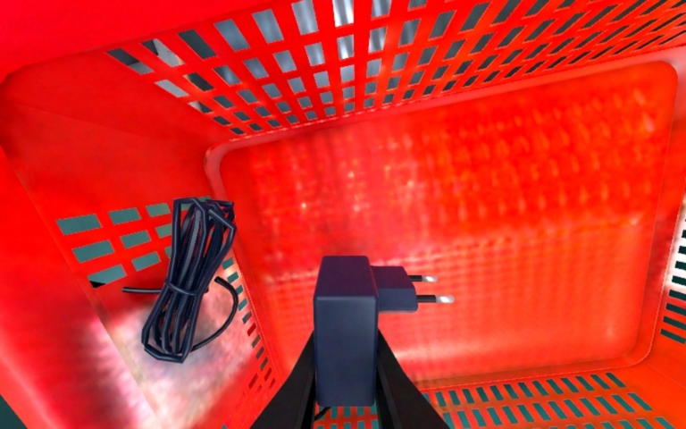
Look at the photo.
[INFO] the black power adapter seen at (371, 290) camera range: 95 mm
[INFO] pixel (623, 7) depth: 83 mm
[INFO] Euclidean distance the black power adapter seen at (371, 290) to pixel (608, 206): 184 mm
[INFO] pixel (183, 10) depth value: 54 mm
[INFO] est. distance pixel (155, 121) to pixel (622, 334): 350 mm
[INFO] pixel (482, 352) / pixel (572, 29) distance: 216 mm
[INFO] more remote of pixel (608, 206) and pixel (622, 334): Pixel (622, 334)
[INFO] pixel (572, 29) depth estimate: 90 mm
